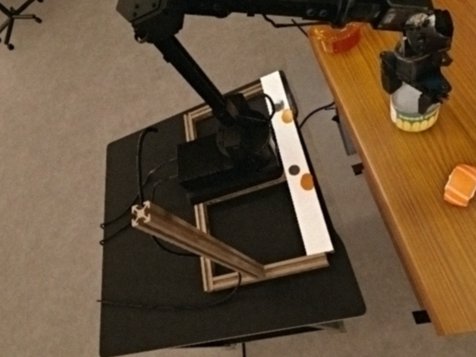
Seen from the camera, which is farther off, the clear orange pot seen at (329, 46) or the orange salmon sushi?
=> clear orange pot
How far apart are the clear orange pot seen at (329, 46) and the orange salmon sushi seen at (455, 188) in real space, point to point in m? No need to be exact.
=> 0.34
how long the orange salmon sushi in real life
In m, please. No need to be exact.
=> 0.06
